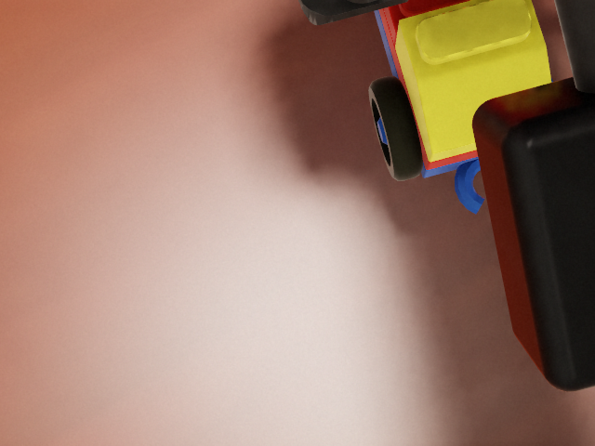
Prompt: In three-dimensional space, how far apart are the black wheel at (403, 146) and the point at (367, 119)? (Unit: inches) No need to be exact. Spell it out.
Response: Five inches.

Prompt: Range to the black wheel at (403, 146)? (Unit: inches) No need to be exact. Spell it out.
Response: Nine inches.

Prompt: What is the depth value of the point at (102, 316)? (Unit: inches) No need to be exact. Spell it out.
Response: Fourteen inches.

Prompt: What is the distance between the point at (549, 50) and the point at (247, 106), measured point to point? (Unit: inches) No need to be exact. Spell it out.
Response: Five inches.

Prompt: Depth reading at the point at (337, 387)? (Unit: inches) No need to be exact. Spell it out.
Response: Thirteen inches.

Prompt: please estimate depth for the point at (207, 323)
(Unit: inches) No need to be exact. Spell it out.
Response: Fourteen inches.

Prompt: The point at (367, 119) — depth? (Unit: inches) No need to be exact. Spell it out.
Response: Fourteen inches.

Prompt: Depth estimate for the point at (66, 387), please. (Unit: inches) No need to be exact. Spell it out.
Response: Fourteen inches.

